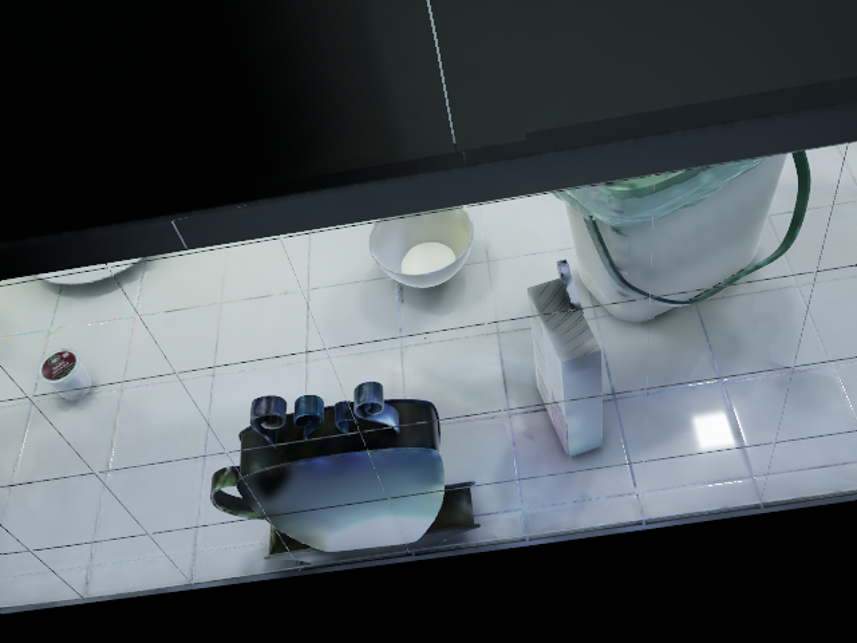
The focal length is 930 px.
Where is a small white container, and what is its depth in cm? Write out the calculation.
Pixel: (66, 365)
Edge pixels: (52, 352), (75, 399)
Apparent size = √((75 - 52)² + (399 - 352)²) = 52 px
Actual size ≈ 6.0 cm
Depth = focal length × actual size / apparent size = 930 × 6.0 / 52 = 107.3 cm
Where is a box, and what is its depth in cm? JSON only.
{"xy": [553, 347], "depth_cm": 82.9}
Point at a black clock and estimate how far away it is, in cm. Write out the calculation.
Pixel: (354, 525)
Edge pixels: (210, 490), (441, 459)
Apparent size = √((441 - 210)² + (490 - 459)²) = 233 px
Actual size ≈ 21.1 cm
Depth = focal length × actual size / apparent size = 930 × 21.1 / 233 = 84.2 cm
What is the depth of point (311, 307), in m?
1.13
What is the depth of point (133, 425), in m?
1.06
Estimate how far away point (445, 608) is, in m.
1.07
